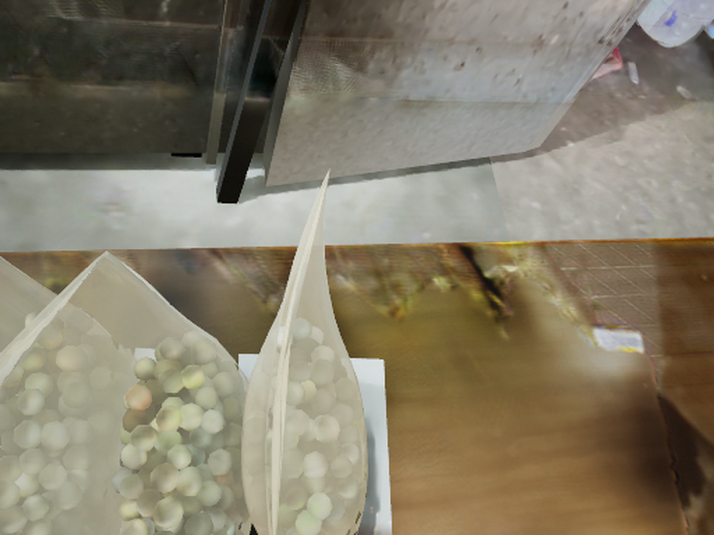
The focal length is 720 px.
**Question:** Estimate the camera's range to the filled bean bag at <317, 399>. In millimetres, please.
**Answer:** Approximately 166 mm.

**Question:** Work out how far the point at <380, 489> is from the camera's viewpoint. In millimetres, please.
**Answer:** Approximately 254 mm.

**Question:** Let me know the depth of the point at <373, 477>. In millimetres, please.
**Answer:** Approximately 255 mm.

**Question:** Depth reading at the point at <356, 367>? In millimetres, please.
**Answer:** Approximately 273 mm.

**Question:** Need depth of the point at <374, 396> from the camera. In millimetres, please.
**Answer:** Approximately 269 mm.

